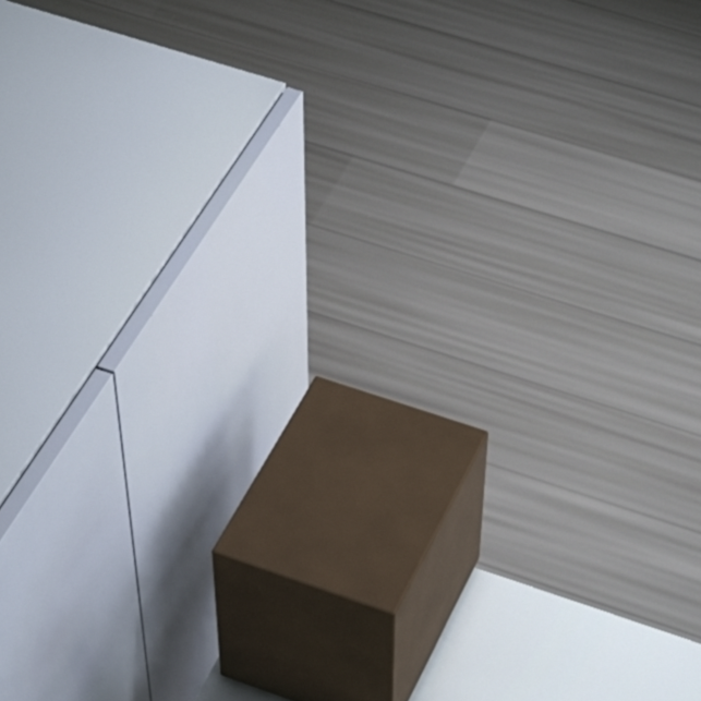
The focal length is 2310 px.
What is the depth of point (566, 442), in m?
3.702
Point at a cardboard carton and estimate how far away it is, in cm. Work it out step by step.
Pixel: (323, 577)
Endpoints: (293, 700), (399, 402)
Apparent size = sqrt((399 - 293)**2 + (700 - 402)**2) = 316 px
Physical size ~ 33.6 cm
Distance from the camera = focal length * physical size / apparent size = 2310 * 33.6 / 316 = 245.6 cm
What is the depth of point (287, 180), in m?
2.424
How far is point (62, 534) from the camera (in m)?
2.123
